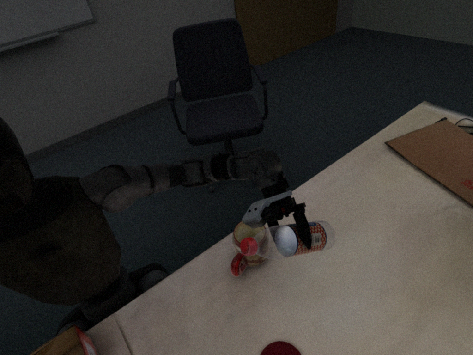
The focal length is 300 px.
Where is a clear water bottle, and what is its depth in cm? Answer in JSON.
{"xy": [288, 237], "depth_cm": 55.7}
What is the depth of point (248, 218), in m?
0.554
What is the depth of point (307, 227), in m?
0.572
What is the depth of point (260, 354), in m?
0.592
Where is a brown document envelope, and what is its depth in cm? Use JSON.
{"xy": [453, 171], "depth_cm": 88.0}
